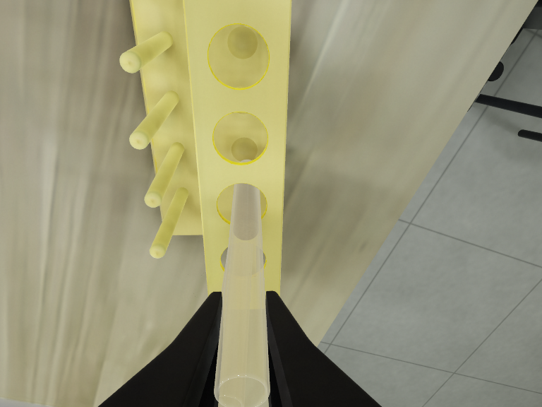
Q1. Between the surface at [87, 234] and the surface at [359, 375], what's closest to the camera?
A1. The surface at [87, 234] is closest.

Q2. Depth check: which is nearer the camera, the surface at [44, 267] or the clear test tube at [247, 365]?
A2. The clear test tube at [247, 365] is closer to the camera.

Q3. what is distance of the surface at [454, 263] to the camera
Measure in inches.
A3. Roughly 49.8 inches.

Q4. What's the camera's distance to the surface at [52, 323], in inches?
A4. Roughly 12.2 inches.

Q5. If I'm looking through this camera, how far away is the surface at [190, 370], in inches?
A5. It's about 2.6 inches away.

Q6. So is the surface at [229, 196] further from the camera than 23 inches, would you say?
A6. nope

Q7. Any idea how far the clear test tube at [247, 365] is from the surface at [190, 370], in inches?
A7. Somewhere around 0.9 inches.

